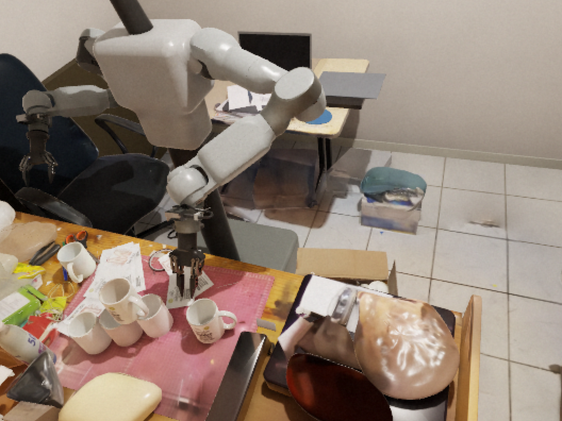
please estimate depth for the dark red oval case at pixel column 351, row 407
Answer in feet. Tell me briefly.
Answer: Roughly 2.8 feet.
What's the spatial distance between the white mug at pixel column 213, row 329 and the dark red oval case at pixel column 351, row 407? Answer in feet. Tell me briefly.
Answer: roughly 1.3 feet
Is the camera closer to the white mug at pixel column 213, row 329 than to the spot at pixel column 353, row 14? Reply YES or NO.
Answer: YES
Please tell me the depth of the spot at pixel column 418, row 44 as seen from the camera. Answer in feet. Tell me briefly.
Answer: Maybe 7.4 feet.
